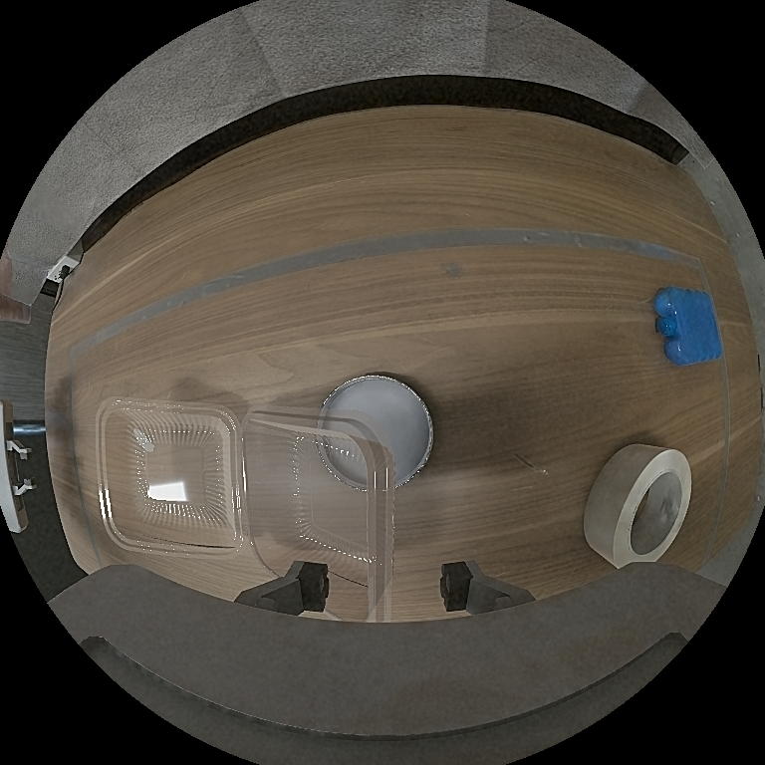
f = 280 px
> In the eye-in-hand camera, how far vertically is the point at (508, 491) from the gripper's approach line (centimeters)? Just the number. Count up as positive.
0.8
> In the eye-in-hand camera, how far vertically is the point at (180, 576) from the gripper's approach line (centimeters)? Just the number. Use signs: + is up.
-14.1
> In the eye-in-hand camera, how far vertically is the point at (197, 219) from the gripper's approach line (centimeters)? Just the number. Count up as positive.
30.1
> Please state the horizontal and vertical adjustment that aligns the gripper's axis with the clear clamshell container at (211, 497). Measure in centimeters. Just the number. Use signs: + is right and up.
[-16.0, -1.0]
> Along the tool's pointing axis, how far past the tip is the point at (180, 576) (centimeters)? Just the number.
12.6
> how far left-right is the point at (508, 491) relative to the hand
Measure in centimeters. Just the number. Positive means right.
10.1
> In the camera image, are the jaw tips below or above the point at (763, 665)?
above
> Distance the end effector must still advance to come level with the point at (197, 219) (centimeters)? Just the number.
11.6
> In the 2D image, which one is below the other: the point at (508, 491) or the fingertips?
the fingertips
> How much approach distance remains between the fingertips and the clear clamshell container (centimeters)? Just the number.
10.6
